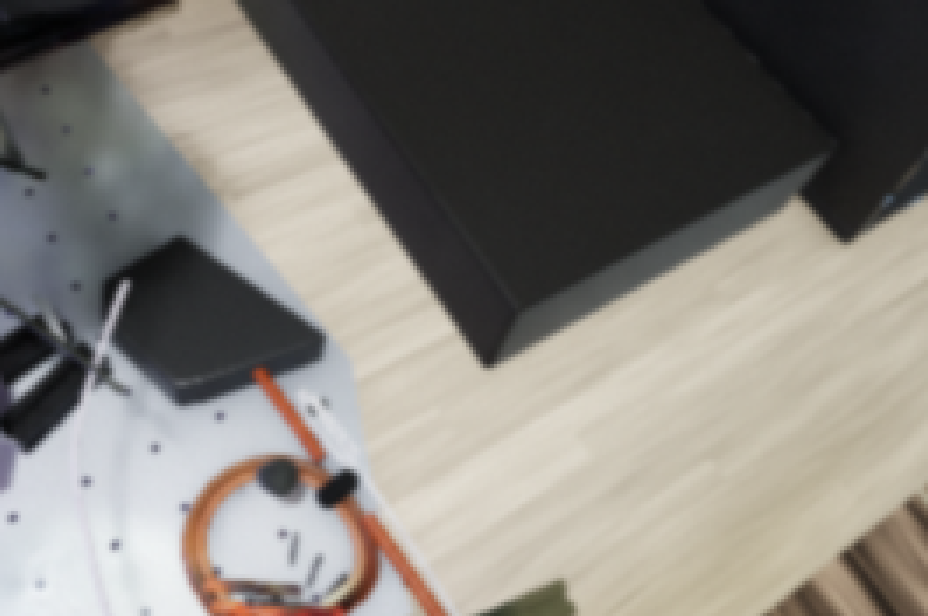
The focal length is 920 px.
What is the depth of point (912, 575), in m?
1.378
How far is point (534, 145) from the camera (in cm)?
62.0
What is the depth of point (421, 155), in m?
0.596
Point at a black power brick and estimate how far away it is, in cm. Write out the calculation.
Location: (218, 320)
Edge pixels: (162, 391), (241, 276)
Span in the image = √((241 − 162)² + (391 − 276)²) = 140 px
Physical span ≈ 8.2 cm
Depth = focal length × physical span ÷ span in the image = 920 × 8.2 ÷ 140 = 53.9 cm
